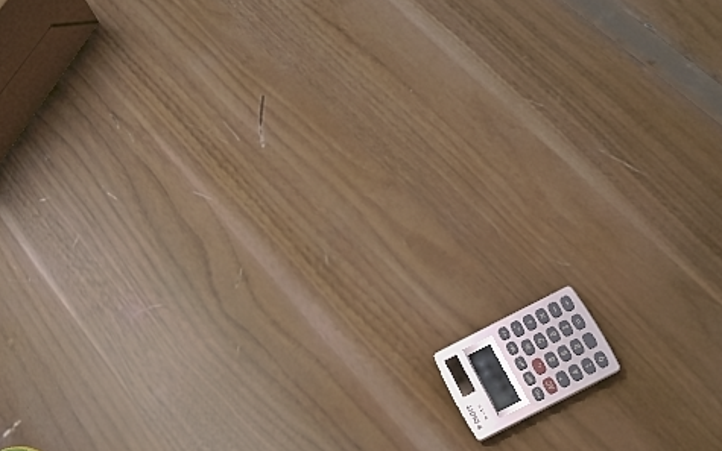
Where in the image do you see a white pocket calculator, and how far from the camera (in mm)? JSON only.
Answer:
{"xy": [520, 375], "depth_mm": 590}

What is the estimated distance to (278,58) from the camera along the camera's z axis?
2.348 feet

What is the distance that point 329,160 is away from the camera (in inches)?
26.64

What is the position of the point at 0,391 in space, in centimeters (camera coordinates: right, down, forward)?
(-21.3, 9.8, 65.1)

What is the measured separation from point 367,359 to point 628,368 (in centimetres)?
14.3

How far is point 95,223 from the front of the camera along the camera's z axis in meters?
0.688

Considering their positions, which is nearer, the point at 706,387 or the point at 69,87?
the point at 706,387

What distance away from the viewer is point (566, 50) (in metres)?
0.679

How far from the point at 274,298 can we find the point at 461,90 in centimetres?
17.3

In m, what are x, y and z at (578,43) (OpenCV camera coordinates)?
(0.134, -0.112, 0.680)

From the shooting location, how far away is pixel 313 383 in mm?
618

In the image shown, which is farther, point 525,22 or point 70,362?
point 525,22

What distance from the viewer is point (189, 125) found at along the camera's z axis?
0.706 m

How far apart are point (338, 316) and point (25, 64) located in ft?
0.863

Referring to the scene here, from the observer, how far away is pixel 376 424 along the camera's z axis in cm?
60.1

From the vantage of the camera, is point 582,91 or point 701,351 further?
point 582,91

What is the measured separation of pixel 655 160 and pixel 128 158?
0.326 meters

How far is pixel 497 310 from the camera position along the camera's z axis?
24.25 inches
